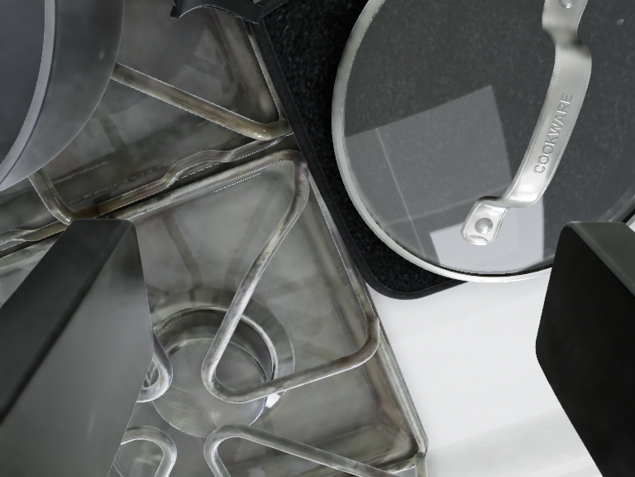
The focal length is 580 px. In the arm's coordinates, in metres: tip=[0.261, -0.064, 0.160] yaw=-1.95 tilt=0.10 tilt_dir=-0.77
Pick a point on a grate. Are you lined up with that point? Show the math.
Grate: at (420, 456)
Where the gripper would land: (311, 83)
Gap right in the picture ≈ 0.067 m
Gap up in the picture ≈ -0.223 m
Picture right, in the arm's axes = (cos(yaw), sin(yaw)) = (cos(-1.95), sin(-1.95)) = (-0.370, -0.929)
Picture up, in the arm's axes = (-sin(yaw), cos(yaw)) = (0.929, -0.370)
Move = gap right * picture right + gap up * picture up = 0.067 * (-0.370, -0.929) + (-0.223) * (0.929, -0.370) = (-0.232, 0.020) m
Goal = tip + move = (0.261, -0.064) + (-0.232, 0.020) = (0.029, -0.044) m
Length of the move = sqrt((-0.232)^2 + 0.020^2) = 0.233 m
Lined up (within 0.02 m)? 0.233 >= 0.02, so no
